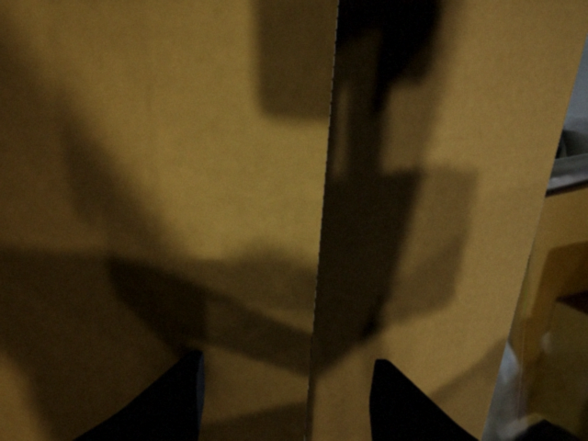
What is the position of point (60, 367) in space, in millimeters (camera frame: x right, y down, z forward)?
(-57, 36, 117)

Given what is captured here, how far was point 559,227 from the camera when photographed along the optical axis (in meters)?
1.012

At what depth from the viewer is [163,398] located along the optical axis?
83 mm

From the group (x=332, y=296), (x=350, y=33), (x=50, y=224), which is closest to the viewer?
(x=50, y=224)

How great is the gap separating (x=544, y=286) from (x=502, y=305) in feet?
2.992

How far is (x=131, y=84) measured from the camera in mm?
89

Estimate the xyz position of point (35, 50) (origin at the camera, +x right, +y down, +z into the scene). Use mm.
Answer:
(-48, -31, 88)

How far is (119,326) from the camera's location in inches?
4.34

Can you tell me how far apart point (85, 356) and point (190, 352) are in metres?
0.028

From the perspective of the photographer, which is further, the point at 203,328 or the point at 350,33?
the point at 350,33

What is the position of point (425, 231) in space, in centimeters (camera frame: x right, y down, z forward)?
(5.4, 0.4, 19.8)

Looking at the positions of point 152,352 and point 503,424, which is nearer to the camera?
point 152,352

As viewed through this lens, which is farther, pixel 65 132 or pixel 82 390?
pixel 82 390

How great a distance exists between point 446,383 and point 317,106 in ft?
0.691

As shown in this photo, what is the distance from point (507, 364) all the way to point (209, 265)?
1181 millimetres

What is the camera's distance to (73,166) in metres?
0.096

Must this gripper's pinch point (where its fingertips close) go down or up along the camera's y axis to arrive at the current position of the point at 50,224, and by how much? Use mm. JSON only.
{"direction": "up", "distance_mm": 36}

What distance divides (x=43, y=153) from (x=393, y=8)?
0.111 meters

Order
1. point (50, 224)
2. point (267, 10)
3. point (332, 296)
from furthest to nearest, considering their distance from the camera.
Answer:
point (332, 296) → point (50, 224) → point (267, 10)

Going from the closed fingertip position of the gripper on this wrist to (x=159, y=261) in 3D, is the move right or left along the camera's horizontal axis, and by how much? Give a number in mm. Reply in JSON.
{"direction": "left", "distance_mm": 27}

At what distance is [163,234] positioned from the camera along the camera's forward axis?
10.0 cm

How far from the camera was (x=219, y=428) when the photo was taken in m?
0.119

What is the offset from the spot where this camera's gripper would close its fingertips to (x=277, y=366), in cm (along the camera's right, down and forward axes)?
(-0.3, -0.3, -0.3)

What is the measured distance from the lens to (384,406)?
0.324ft

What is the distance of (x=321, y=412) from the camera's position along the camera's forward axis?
0.669ft

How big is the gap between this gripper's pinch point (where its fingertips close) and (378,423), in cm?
2.3

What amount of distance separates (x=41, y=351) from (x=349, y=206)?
0.342 ft
